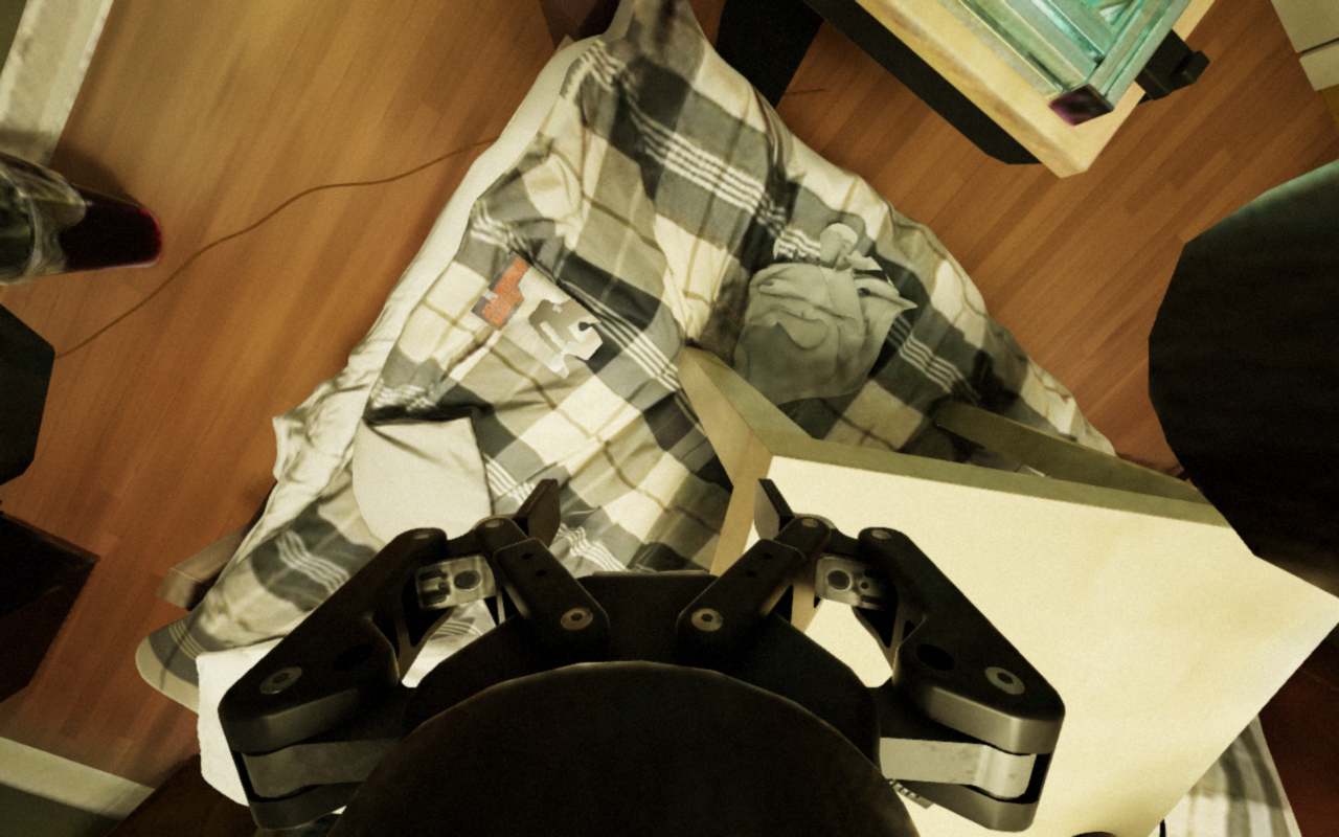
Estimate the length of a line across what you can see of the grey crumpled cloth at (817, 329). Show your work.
Physical size ≈ 21.9 cm
Edges: (765, 268), (863, 382)
Apparent size = √((863 − 765)² + (382 − 268)²) = 150 px
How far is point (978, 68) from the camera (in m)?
0.388
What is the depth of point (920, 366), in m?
0.675
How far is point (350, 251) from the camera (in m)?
1.145
